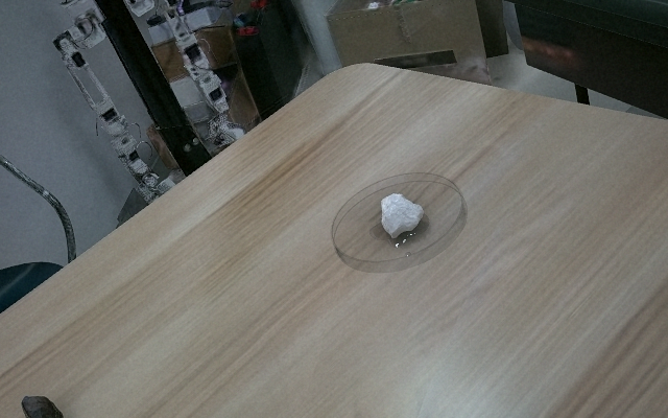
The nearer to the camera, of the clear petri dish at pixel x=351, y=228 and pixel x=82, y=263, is the clear petri dish at pixel x=351, y=228.
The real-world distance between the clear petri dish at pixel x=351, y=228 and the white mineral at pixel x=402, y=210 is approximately 2 inches.
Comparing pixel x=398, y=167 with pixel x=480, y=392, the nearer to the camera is pixel x=480, y=392.
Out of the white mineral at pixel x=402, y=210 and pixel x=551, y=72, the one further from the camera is pixel x=551, y=72.
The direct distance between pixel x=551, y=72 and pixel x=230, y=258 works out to 18 inches.
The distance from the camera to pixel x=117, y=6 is 71 inches.
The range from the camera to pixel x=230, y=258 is 21 inches.
